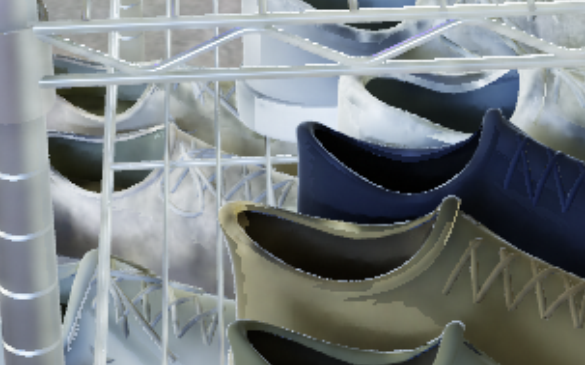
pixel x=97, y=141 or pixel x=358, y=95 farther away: pixel x=97, y=141
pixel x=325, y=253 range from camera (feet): 4.8
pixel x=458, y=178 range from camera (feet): 4.9
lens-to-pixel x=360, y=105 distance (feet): 5.0
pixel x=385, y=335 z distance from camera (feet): 4.6
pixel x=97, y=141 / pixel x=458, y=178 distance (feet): 1.4
